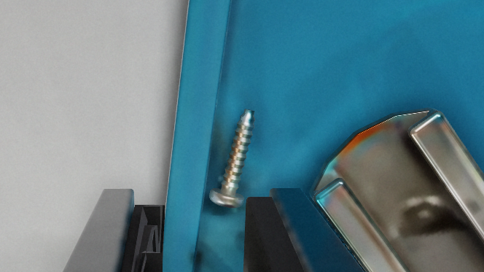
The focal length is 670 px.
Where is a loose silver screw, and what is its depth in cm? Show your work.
Position in the image: (231, 179)
Opposite edges: (225, 207), (237, 121)
Size in the image = √((237 - 225)² + (207 - 121)²) = 87 px
True size ≈ 1.2 cm
Distance from the camera = focal length · true size / size in the image = 670 · 1.2 / 87 = 9.2 cm
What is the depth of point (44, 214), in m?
0.106
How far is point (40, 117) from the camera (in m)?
0.100
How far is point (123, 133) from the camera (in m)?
0.101
